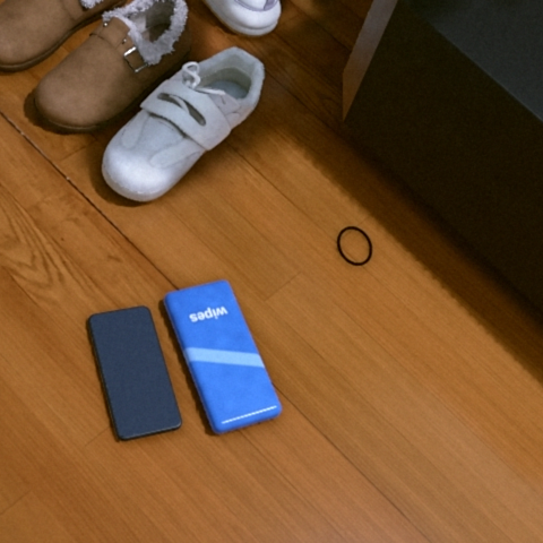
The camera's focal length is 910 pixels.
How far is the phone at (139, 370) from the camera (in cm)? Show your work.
Actual span ≈ 7.0 cm
Edge pixels: (101, 380), (166, 364)
Span in the image = sqrt((166 - 101)^2 + (380 - 364)^2) = 67 px
Distance = focal length * actual span / span in the image = 910 * 7.0 / 67 = 95.1 cm
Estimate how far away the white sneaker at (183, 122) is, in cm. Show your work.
Actual span ≈ 9.8 cm
Edge pixels: (153, 90), (209, 149)
Span in the image = sqrt((209 - 153)^2 + (149 - 90)^2) = 81 px
Distance = focal length * actual span / span in the image = 910 * 9.8 / 81 = 110.1 cm
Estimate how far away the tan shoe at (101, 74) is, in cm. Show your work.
Actual span ≈ 23.5 cm
Edge pixels: (44, 123), (185, 3)
Span in the image = sqrt((185 - 44)^2 + (123 - 3)^2) = 185 px
Distance = focal length * actual span / span in the image = 910 * 23.5 / 185 = 115.6 cm
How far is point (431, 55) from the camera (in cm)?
100.6
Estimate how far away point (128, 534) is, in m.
0.876
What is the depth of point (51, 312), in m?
0.985
